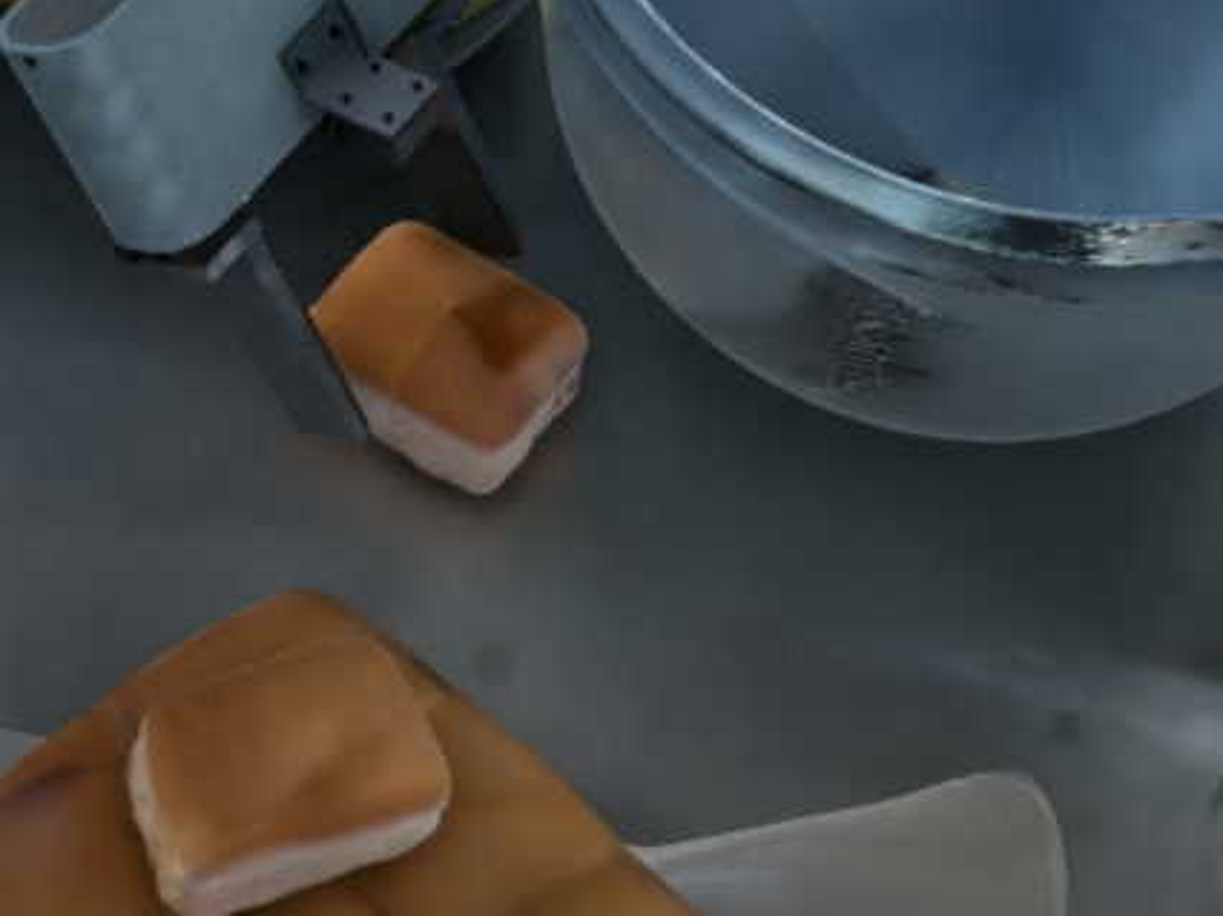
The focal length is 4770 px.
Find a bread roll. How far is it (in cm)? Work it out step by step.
Pixel: (440, 368)
Endpoints: (346, 270), (542, 430)
Span in pixels = √((542 − 346)² + (430 − 270)²) = 253 px
Real span ≈ 8.5 cm
Distance = focal length × real span / span in pixels = 4770 × 8.5 / 253 = 160.3 cm
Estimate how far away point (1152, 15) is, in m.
1.716
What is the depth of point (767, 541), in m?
1.610
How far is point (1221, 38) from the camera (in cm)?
170.1
